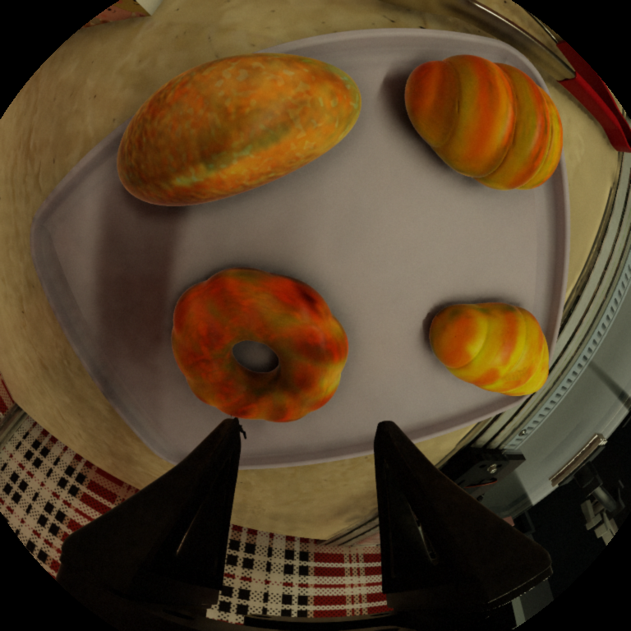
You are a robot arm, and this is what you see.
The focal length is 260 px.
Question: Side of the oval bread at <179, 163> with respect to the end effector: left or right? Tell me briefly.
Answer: Easy: left.

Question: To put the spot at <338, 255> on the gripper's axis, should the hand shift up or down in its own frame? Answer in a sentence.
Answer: To aim directly at the spot at <338, 255>, the end effector must shift, in its own frame, up.

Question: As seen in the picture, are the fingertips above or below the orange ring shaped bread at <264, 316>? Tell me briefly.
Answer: The fingertips appear below the orange ring shaped bread at <264, 316> in the picture.

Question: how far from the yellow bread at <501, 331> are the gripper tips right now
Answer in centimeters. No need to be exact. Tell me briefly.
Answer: Approximately 12 centimeters.

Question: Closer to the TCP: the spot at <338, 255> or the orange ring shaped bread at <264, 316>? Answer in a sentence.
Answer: The orange ring shaped bread at <264, 316> is nearest.

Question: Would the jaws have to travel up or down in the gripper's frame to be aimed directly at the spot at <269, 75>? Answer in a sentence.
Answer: In the gripper's frame, pointing straight at the spot at <269, 75> requires the gripper to move up.

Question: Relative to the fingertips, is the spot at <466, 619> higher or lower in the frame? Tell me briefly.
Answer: In the frame, the spot at <466, 619> appears lower than the fingertips.

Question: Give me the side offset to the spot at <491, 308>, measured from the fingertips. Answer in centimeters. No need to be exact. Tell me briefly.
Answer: Estimate: 11 centimeters to the right.

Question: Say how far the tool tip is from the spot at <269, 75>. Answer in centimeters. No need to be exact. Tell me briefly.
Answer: About 13 centimeters.

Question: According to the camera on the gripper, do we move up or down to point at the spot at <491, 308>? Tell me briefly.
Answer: Looks like up.

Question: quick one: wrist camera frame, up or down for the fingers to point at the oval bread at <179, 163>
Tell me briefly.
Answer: Direction: up.

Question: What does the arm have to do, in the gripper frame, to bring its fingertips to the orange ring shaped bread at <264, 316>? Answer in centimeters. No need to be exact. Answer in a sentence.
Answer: Move 2 centimeters to the left, 3 centimeters up and 4 centimeters forward.

